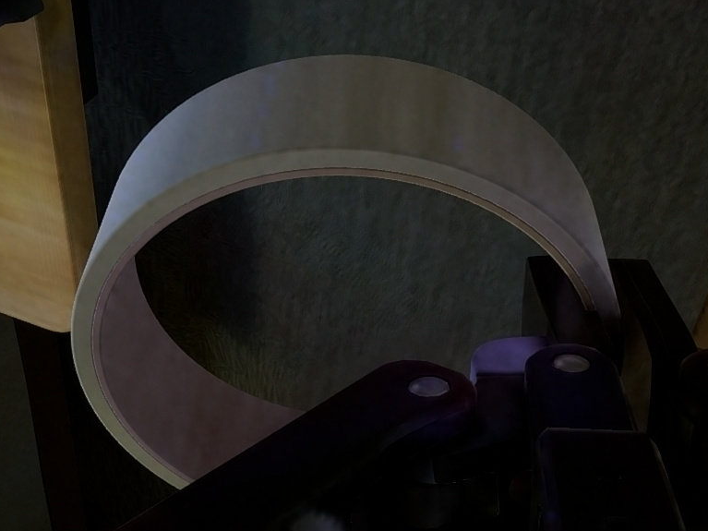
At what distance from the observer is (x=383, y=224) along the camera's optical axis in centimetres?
134.3

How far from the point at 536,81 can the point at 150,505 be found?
1287mm

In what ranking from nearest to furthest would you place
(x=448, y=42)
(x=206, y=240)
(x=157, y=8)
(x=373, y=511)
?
(x=373, y=511), (x=448, y=42), (x=157, y=8), (x=206, y=240)

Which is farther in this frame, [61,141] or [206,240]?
[206,240]

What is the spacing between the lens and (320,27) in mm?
1199

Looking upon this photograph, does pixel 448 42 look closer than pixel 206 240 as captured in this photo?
Yes

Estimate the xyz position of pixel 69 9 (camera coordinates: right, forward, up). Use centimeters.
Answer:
(-9.5, 33.0, 8.5)

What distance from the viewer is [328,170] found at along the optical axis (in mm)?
129

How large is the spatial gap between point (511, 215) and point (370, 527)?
4.5 cm

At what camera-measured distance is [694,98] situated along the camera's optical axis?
107.1cm

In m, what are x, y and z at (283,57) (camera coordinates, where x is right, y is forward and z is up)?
(-0.089, 1.246, 0.263)

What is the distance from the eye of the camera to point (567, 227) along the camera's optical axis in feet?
0.44

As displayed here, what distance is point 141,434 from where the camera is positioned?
16.6 centimetres

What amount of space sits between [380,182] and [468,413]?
119.4 centimetres

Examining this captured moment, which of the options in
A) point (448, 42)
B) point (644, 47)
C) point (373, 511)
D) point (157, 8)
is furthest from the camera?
point (157, 8)

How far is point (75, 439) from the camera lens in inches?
77.47

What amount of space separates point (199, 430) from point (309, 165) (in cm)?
7.1

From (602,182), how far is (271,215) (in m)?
0.48

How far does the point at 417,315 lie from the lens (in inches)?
55.81

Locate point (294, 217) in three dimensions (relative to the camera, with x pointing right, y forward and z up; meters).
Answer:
(-0.085, 1.398, 0.068)

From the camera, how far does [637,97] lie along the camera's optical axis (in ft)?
3.59

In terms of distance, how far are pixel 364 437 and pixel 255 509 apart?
17 millimetres

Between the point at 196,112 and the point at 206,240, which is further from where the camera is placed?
the point at 206,240
